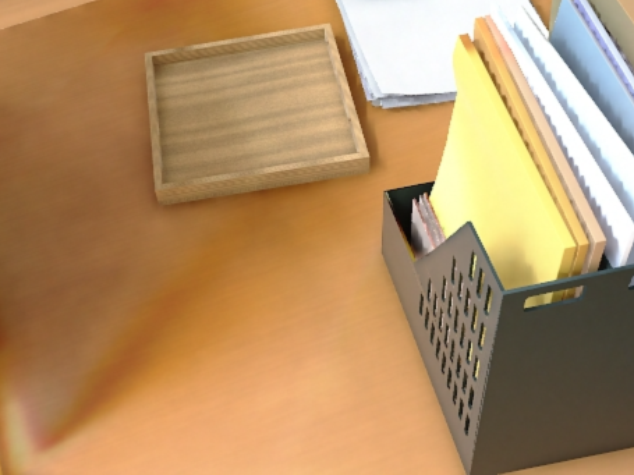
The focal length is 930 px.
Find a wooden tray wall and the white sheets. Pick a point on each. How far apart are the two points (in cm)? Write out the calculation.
Wooden tray wall: pixel (199, 183), depth ≈ 98.3 cm
White sheets: pixel (407, 102), depth ≈ 105.0 cm
Gap in the image plane ≈ 25.2 cm
Depth gap = 105.0 − 98.3 = 6.7 cm
Straight-line distance = √(gap in the image plane² + depth gap²) = √(25.2² + 6.7²) = 26.1 cm
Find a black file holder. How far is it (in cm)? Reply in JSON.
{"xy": [576, 360], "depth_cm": 64.0}
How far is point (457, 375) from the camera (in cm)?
72.8
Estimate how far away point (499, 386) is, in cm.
65.2
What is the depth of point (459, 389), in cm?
72.9
